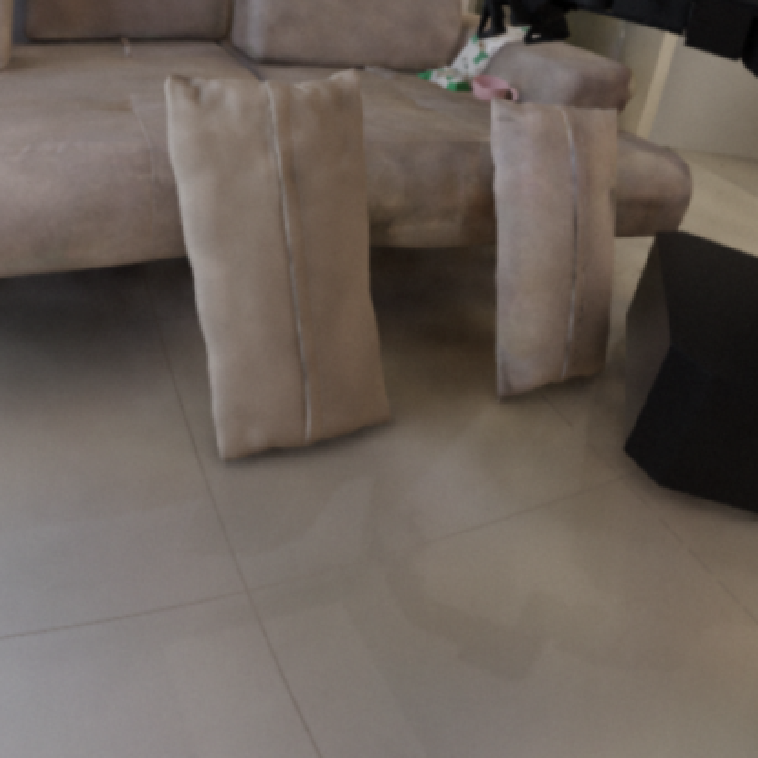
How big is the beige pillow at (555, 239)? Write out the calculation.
Physical size ≈ 47.4 cm
Opposite edges: (555, 104), (555, 381)
Size in pixels = 381 - 104 = 277 px
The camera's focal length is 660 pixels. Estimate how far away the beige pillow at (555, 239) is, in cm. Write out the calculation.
Distance from the camera = focal length * physical size / size in pixels = 660 * 47.4 / 277 = 112.9 cm
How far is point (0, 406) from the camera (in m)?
0.858
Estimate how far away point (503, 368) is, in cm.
110.0
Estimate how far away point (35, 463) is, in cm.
78.8
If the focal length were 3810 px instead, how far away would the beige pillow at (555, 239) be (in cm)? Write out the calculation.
Distance from the camera = focal length * physical size / size in pixels = 3810 * 47.4 / 277 = 652.0 cm
